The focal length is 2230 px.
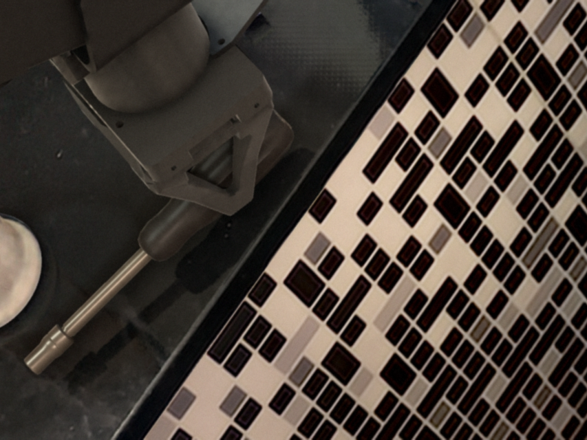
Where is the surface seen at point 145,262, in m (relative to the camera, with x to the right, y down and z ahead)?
(-0.070, 0.020, 1.054)

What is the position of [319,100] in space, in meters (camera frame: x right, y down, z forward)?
(0.013, -0.058, 1.076)

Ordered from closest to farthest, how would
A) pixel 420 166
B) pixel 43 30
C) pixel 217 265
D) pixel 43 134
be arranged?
pixel 43 30 < pixel 217 265 < pixel 43 134 < pixel 420 166

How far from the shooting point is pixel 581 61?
4.250ft

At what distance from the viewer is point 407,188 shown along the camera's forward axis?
48.18 inches

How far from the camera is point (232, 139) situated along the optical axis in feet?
3.429

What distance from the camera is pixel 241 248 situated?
105.6 cm

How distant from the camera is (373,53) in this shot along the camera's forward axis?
107.4cm

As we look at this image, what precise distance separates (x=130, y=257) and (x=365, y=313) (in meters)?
0.203

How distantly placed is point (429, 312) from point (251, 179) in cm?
28.0

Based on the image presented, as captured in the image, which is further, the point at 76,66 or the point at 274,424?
the point at 274,424

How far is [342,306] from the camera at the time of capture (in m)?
1.225

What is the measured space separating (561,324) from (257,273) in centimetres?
38.5

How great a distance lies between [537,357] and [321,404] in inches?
7.95

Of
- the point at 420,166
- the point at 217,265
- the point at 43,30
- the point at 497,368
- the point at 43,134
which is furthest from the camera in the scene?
the point at 497,368

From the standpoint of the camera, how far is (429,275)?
1.273 meters

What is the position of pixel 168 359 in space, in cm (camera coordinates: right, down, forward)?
(-5.9, 6.5, 104.5)

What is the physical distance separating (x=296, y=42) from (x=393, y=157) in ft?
0.423

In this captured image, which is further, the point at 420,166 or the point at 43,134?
the point at 420,166

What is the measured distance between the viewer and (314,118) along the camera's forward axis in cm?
107.2

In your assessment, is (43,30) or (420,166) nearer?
(43,30)

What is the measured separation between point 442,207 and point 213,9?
0.311 m

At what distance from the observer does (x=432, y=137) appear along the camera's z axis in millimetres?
1221
